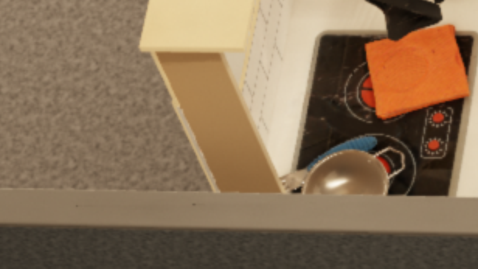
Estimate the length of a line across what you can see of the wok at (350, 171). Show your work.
True size ≈ 10.6 cm
Edges: (308, 171), (400, 171)
Size in the image = 400 - 308 = 92 px
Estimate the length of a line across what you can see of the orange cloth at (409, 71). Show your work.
True size ≈ 10.6 cm
Edges: (372, 81), (462, 59)
Size in the image = sqrt((462 - 372)^2 + (81 - 59)^2) = 93 px
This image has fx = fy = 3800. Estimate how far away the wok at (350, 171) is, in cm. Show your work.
Depth = focal length * true size / size in the image = 3800 * 10.6 / 92 = 437.8 cm
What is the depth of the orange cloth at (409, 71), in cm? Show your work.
Depth = focal length * true size / size in the image = 3800 * 10.6 / 93 = 433.1 cm
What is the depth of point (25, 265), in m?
4.086
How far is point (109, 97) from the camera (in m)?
5.264
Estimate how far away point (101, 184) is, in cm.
518.1
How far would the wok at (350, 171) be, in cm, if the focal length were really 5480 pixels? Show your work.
Depth = focal length * true size / size in the image = 5480 * 10.6 / 92 = 631.4 cm
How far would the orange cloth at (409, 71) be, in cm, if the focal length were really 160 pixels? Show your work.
Depth = focal length * true size / size in the image = 160 * 10.6 / 93 = 18.2 cm
